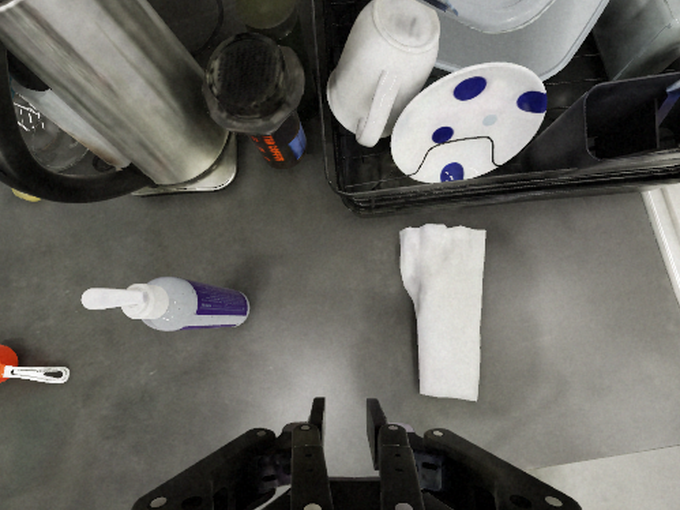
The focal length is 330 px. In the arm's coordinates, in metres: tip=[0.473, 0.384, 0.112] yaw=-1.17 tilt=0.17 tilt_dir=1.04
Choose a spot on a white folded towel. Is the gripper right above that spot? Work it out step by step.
White folded towel: pixel (446, 347)
Spot straight below the gripper: (357, 365)
Gap right in the image ≈ 0.102 m
Gap up in the image ≈ 0.023 m
Image right, in the arm's axes = (cos(yaw), sin(yaw)) = (cos(-1.17), sin(-1.17)) = (0.390, -0.921)
Image up, in the arm's axes = (-sin(yaw), cos(yaw)) = (0.921, 0.390)
Move = gap right × image right + gap up × image up = 0.102 × (0.390, -0.921) + 0.023 × (0.921, 0.390) = (0.061, -0.085) m
Goal = tip + move = (0.473, 0.384) + (0.061, -0.085) = (0.534, 0.299) m
Distance to move = √(0.061² + (-0.085)²) = 0.105 m
Lined up (within 0.02 m)? 0.105 ≥ 0.02, so no
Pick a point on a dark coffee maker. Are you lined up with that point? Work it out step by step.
Dark coffee maker: pixel (263, 82)
Spot straight below the gripper: (357, 365)
Gap right in the image ≈ -0.078 m
Gap up in the image ≈ 0.268 m
Image right, in the arm's axes = (cos(yaw), sin(yaw)) = (cos(-1.17), sin(-1.17)) = (0.390, -0.921)
Image up, in the arm's axes = (-sin(yaw), cos(yaw)) = (0.921, 0.390)
Move = gap right × image right + gap up × image up = -0.078 × (0.390, -0.921) + 0.268 × (0.921, 0.390) = (0.216, 0.176) m
Goal = tip + move = (0.473, 0.384) + (0.216, 0.176) = (0.689, 0.560) m
Distance to move = √(0.216² + 0.176²) = 0.279 m
Lined up (within 0.02 m)? 0.279 ≥ 0.02, so no
